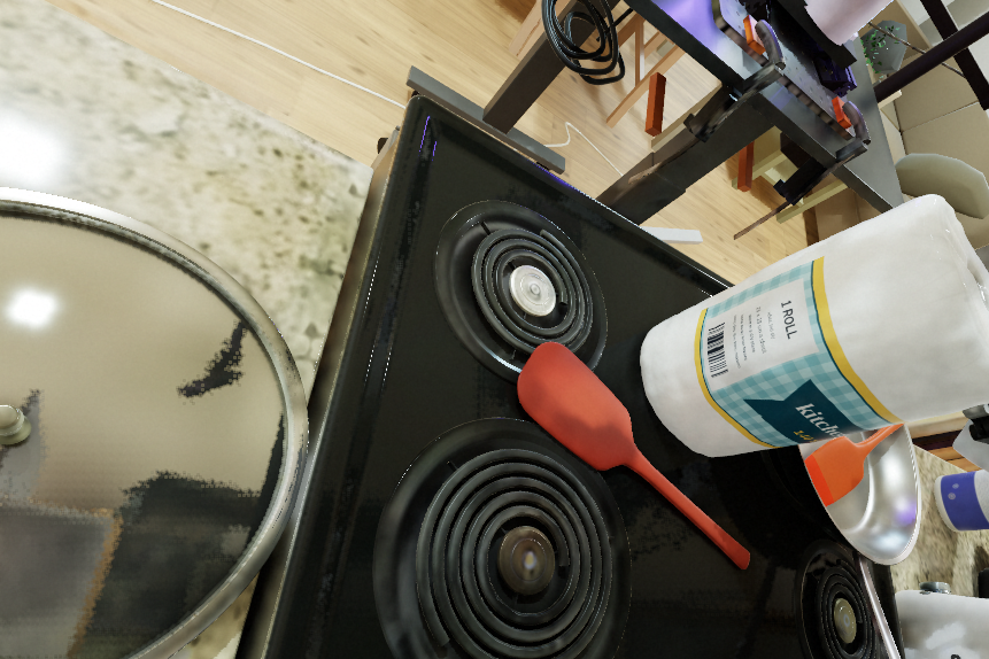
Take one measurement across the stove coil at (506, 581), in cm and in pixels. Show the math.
Actual size ≈ 15.5 cm
Edges: (473, 658), (559, 463)
Size in the image = √((559 - 473)² + (658 - 463)²) = 213 px
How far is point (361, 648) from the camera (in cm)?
34.5
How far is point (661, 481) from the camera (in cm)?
53.6
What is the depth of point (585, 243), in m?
0.59
